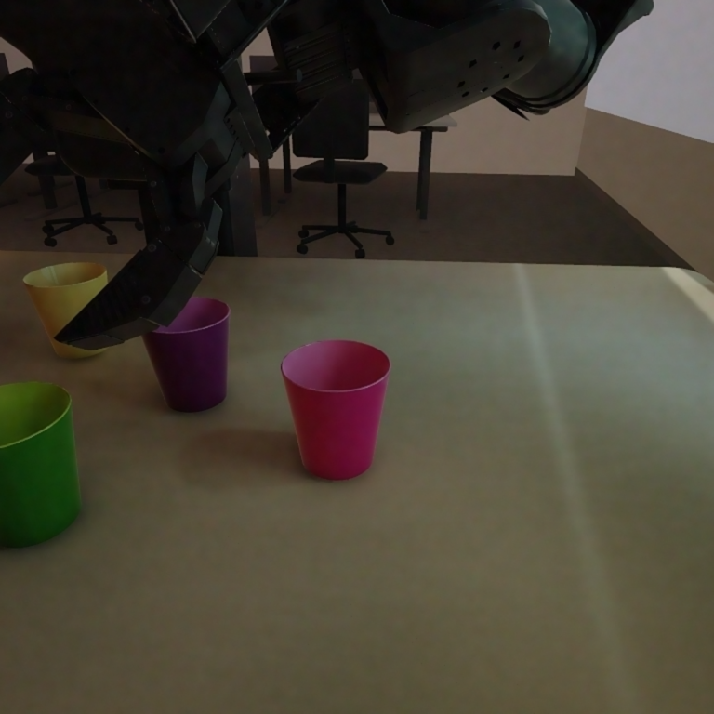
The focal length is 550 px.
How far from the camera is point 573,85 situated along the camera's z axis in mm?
462

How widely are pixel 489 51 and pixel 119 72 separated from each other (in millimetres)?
201

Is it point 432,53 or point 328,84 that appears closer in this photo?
point 432,53

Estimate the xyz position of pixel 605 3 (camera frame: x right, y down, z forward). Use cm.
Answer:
(20.5, -29.1, 45.1)

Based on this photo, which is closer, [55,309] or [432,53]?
[432,53]

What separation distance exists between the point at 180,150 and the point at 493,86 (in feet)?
0.65

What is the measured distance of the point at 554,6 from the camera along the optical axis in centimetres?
38.6

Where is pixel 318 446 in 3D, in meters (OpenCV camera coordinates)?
(-0.027, 0.062, 0.381)

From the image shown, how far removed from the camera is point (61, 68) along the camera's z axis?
1.032 feet

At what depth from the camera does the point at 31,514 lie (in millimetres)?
330

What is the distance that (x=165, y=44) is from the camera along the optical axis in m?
0.29

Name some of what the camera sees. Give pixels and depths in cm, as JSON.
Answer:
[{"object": "purple plastic cup", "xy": [195, 388], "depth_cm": 46.3}, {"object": "pink plastic cup", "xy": [338, 408], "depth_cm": 35.8}]

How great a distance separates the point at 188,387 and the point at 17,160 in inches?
8.08

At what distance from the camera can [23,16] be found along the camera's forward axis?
1.938 ft

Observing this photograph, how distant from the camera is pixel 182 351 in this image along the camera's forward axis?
1.443 feet

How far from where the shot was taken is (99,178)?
717 millimetres

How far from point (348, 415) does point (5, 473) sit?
0.20 metres
